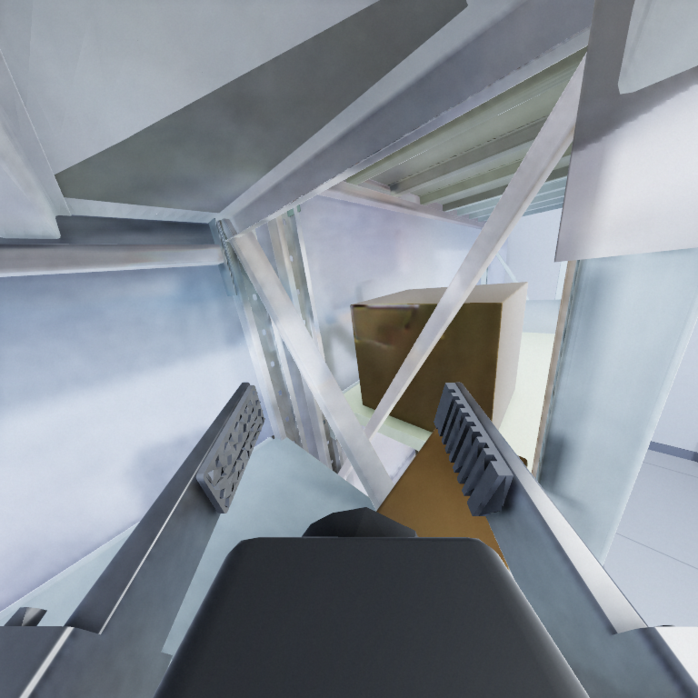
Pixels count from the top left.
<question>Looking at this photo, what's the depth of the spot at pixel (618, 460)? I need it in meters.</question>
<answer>Approximately 0.094 m.</answer>
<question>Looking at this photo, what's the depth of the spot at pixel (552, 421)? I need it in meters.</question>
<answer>Approximately 0.106 m.</answer>
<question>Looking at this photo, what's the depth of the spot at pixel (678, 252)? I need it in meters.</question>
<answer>Approximately 0.069 m.</answer>
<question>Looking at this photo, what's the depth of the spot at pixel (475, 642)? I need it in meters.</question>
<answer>Approximately 0.013 m.</answer>
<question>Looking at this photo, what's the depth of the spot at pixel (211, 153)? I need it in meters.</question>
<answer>Approximately 0.148 m.</answer>
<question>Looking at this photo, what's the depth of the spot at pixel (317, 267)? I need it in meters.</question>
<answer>Approximately 0.470 m.</answer>
